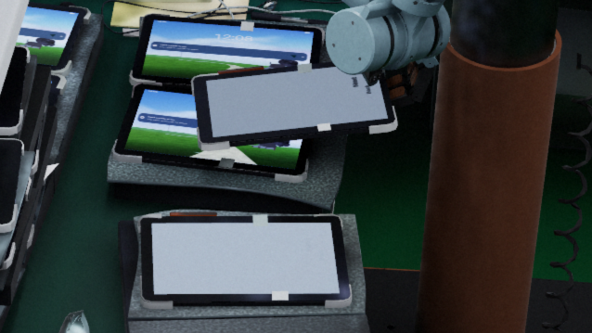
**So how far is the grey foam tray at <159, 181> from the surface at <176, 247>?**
0.5 feet

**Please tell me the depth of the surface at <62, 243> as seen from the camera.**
9.8 feet

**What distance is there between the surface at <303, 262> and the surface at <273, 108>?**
0.8 feet

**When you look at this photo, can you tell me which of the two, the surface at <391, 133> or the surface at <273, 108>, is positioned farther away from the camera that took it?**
the surface at <391, 133>

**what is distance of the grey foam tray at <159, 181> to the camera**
9.9 feet

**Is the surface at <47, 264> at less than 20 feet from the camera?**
yes

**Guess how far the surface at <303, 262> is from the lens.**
9.5 feet

